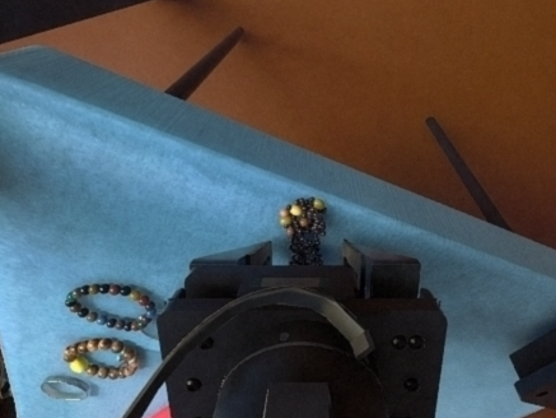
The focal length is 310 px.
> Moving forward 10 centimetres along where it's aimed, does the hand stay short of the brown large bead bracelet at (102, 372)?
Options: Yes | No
No
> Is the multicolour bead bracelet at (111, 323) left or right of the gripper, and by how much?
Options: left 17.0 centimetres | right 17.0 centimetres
left 17.0 centimetres
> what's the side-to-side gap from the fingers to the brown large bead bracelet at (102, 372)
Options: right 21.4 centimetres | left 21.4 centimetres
left 21.4 centimetres
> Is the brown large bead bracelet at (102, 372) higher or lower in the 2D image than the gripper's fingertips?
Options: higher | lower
lower
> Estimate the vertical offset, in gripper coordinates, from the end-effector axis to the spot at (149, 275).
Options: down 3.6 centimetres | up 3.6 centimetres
down 3.6 centimetres
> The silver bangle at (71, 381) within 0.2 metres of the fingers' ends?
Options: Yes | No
No
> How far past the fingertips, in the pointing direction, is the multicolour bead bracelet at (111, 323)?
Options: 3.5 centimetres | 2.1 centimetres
3.5 centimetres
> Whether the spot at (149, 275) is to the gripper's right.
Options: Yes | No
No
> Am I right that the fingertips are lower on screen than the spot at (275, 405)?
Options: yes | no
no
